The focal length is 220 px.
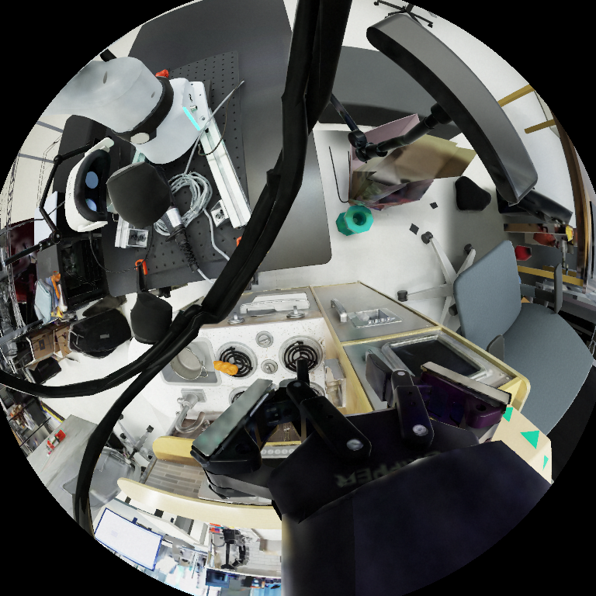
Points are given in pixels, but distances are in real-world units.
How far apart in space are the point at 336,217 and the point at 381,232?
0.269 m

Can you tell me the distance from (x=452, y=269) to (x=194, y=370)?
1376mm

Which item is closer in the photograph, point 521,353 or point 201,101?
point 201,101

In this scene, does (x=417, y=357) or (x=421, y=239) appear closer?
(x=417, y=357)

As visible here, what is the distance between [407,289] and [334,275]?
465 mm

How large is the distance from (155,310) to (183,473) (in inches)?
27.26

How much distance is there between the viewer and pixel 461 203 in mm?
1010

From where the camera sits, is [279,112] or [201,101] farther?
[279,112]

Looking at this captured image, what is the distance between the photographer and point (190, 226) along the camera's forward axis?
409 millimetres

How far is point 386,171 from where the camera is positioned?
54.8 centimetres

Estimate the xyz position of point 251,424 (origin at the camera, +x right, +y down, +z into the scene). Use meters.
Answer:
(-0.021, 0.056, 0.084)

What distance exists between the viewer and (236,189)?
1.179ft

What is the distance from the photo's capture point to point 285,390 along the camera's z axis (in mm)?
116

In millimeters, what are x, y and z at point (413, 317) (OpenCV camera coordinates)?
(320, 55, 544)

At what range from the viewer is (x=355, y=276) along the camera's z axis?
1.169 metres

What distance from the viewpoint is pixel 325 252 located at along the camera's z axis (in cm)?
44.2

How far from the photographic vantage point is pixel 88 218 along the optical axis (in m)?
0.271
